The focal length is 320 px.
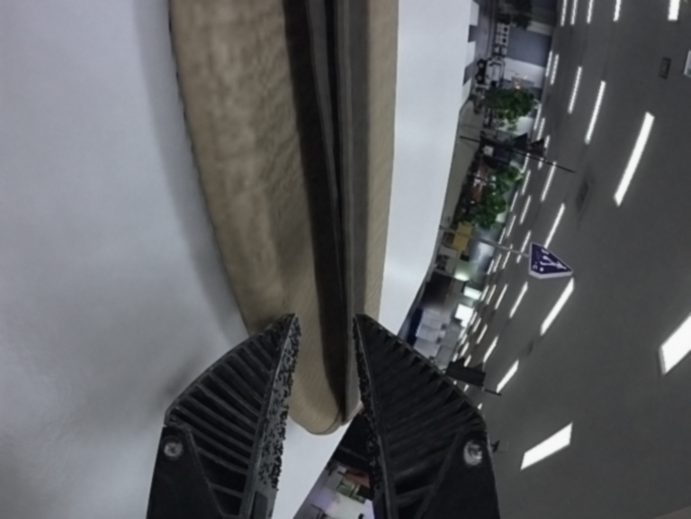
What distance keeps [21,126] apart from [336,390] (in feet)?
0.699

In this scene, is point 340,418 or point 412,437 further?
point 340,418

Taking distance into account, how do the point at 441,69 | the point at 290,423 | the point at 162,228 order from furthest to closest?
the point at 441,69
the point at 290,423
the point at 162,228

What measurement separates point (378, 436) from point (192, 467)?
0.044 metres

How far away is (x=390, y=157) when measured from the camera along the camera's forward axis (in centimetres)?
9.8

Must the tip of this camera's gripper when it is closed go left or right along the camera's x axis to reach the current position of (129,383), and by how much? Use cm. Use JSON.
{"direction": "left", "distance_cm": 5.3}

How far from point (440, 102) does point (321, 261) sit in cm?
25.3

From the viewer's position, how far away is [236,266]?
8.8 centimetres

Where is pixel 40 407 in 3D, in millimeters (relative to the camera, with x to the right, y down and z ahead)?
(-69, 34, 44)

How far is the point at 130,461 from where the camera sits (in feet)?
0.240

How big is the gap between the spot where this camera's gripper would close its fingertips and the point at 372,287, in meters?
0.028

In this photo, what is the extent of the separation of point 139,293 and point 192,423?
4.1 centimetres

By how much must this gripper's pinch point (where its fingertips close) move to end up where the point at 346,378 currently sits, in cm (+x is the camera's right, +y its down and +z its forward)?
(0.7, 3.9, 4.5)

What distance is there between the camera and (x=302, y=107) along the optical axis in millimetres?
86

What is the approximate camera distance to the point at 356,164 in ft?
0.265

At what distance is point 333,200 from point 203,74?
0.160 ft

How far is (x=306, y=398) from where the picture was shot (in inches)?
6.38

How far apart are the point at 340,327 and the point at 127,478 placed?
145 mm

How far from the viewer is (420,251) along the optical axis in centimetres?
46.2

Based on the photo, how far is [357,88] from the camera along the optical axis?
6.8 cm

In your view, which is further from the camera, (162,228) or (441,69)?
(441,69)

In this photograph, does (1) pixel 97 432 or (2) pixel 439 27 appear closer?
(1) pixel 97 432

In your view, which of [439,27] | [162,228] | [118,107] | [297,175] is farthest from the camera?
[439,27]

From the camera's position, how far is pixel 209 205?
0.250ft

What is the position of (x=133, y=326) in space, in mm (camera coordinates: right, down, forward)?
(-54, 17, 69)

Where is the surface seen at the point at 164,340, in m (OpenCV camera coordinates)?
(-0.052, 0.023, 0.080)

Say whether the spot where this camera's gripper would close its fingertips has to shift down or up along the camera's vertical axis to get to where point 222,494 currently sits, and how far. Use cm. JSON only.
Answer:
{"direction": "down", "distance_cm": 3.4}
